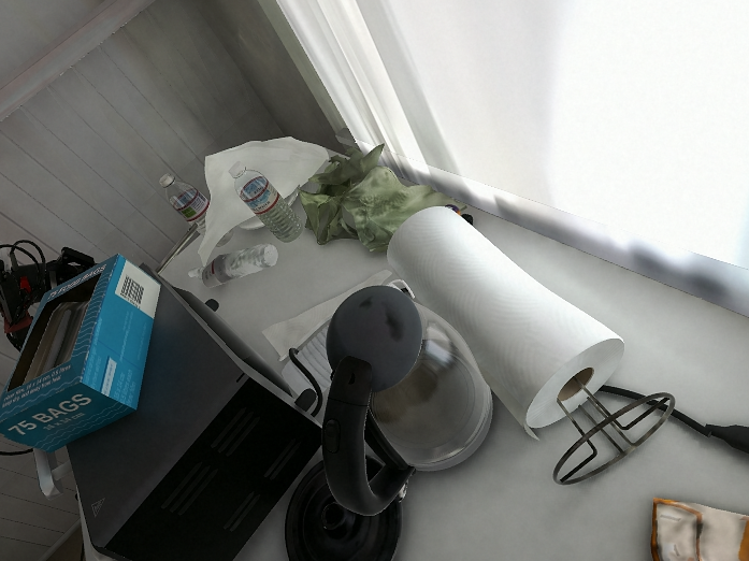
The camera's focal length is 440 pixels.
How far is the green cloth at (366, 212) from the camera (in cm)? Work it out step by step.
Physical span: about 25.6 cm
Endpoints: (309, 229), (438, 192)
Apparent span = sqrt((438 - 309)^2 + (229 - 192)^2) = 134 px
Distance from the camera = focal length * physical span / apparent span = 440 * 25.6 / 134 = 84.1 cm
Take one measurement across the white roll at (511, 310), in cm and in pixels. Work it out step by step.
Physical span: about 28.6 cm
Endpoints: (426, 208), (586, 400)
Apparent span = sqrt((586 - 426)^2 + (400 - 208)^2) = 250 px
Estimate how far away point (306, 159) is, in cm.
86.4
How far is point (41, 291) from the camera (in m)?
0.804
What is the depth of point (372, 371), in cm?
40.1
